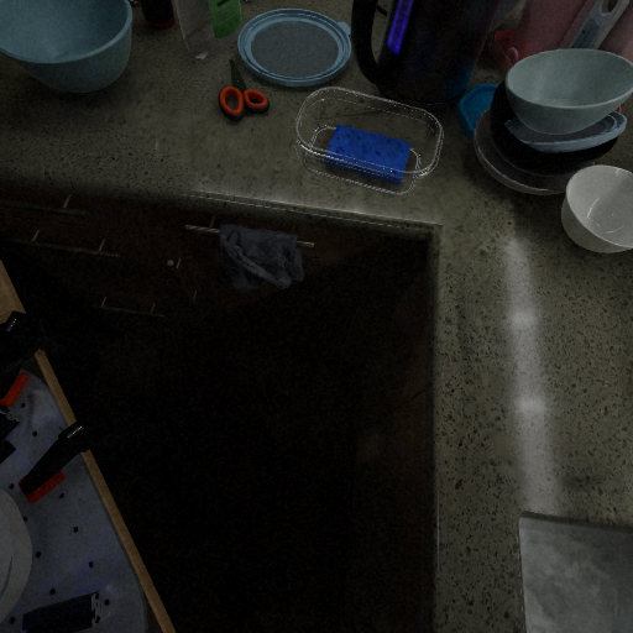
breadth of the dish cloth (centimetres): 13
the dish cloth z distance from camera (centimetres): 60
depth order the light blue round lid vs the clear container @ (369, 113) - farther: light blue round lid
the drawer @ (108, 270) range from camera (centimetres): 84
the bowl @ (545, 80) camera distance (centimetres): 55
